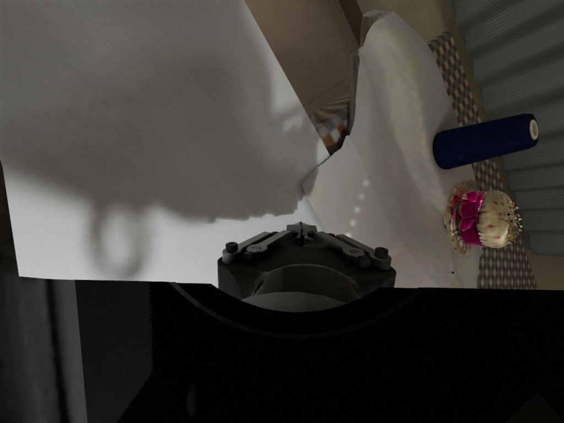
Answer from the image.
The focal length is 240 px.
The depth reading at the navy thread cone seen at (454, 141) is 35 centimetres.
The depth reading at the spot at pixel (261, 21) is 115 centimetres.
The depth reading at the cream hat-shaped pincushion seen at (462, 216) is 37 centimetres.
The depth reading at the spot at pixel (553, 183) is 119 centimetres.
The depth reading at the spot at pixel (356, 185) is 31 centimetres.
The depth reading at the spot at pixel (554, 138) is 113 centimetres.
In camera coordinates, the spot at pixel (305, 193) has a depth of 27 centimetres.
